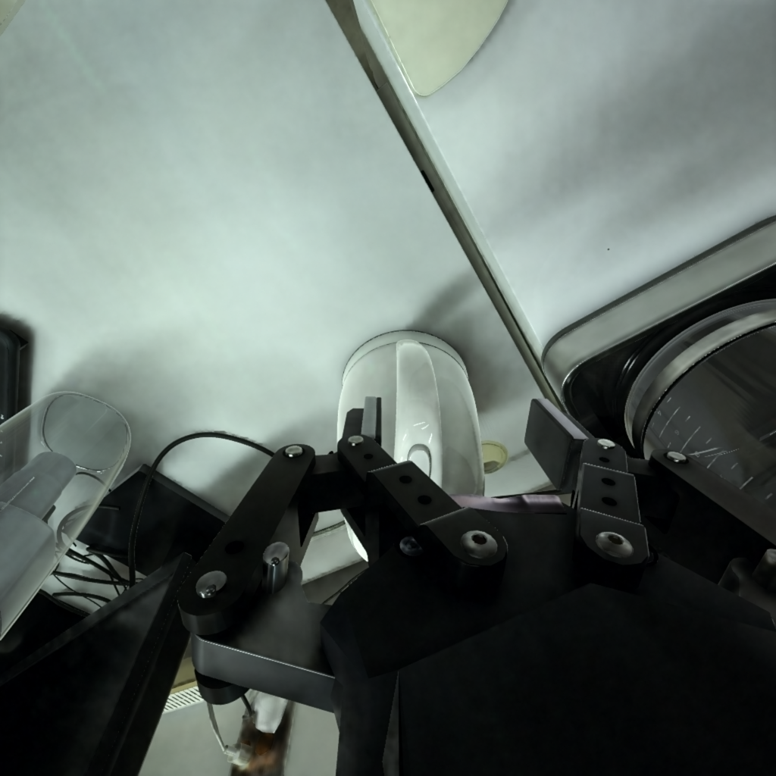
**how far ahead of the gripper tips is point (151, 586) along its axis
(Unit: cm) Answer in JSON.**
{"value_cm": 14.4}

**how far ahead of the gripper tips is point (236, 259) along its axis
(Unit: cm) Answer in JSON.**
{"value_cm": 28.1}

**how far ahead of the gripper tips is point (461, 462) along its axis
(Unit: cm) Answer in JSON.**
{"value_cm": 12.0}

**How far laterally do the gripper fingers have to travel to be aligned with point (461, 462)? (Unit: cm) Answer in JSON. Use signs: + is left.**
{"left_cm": -3.2}

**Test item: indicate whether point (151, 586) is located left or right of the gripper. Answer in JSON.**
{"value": "left"}

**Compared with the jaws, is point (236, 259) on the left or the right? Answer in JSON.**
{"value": "left"}

